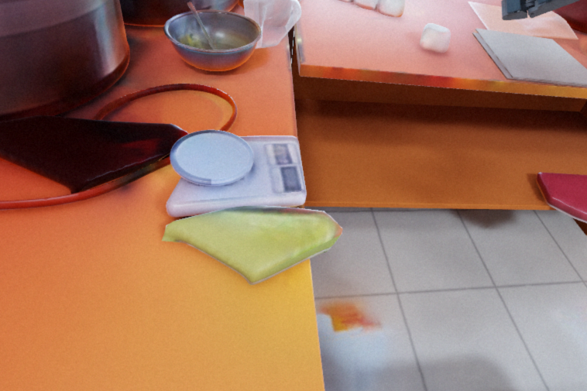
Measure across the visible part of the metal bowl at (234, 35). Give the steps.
Physical span ~ 16.8 cm
Edge pixels: (170, 40), (258, 40)
Span in pixels = 258 - 170 = 88 px
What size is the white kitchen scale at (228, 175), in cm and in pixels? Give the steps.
Physical span ~ 18.2 cm
Edge pixels: (178, 174), (301, 163)
Span in pixels = sqrt((301 - 178)**2 + (174 - 163)**2) = 123 px
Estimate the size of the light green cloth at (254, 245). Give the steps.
Physical span ~ 18.6 cm
Edge pixels: (189, 245), (332, 245)
Span in pixels = 332 - 189 = 143 px
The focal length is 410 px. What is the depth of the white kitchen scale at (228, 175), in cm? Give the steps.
Distance = focal length * physical span / span in pixels = 410 * 18.2 / 123 = 60.7 cm
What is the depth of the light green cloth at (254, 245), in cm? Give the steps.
Distance = focal length * physical span / span in pixels = 410 * 18.6 / 143 = 53.3 cm
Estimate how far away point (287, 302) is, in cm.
49.1
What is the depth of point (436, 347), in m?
1.370
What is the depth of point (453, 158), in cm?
150.2
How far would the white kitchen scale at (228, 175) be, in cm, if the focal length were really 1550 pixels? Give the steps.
Distance = focal length * physical span / span in pixels = 1550 * 18.2 / 123 = 229.3 cm
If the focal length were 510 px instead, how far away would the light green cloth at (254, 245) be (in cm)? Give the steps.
Distance = focal length * physical span / span in pixels = 510 * 18.6 / 143 = 66.3 cm
